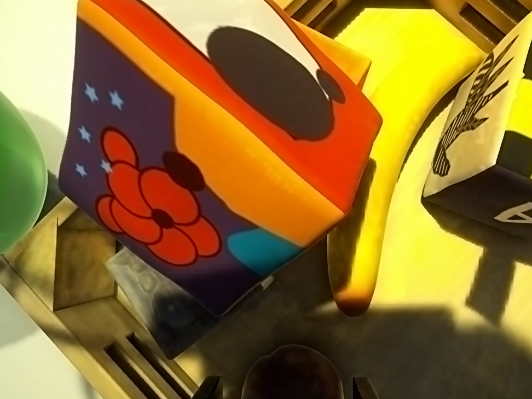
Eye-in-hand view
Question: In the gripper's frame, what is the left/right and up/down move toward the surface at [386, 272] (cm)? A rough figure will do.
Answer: Move 6 centimetres right and 5 centimetres up.

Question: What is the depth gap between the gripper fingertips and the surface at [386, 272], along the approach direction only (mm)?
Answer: About 45 millimetres.

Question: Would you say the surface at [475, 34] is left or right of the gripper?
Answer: right

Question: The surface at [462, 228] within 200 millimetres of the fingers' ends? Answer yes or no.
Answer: yes

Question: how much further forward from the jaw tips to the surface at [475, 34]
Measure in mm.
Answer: Roughly 40 millimetres.

